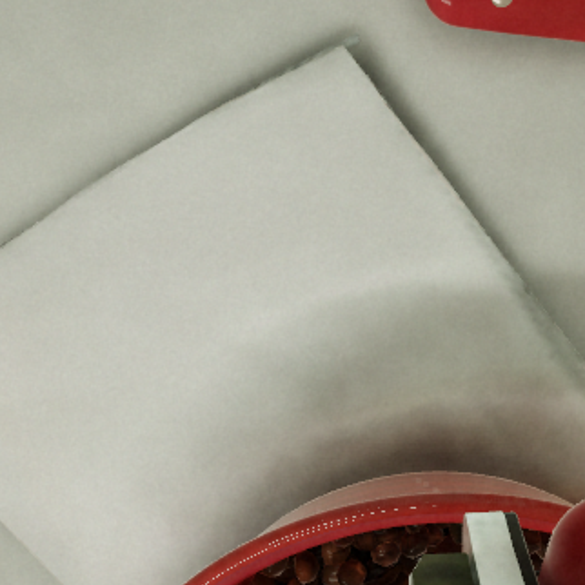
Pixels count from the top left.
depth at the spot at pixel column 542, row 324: 12.5 inches
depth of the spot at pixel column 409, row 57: 11.6 inches
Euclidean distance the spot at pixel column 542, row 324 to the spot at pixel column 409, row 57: 2.8 inches
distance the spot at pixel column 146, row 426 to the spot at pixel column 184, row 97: 3.3 inches
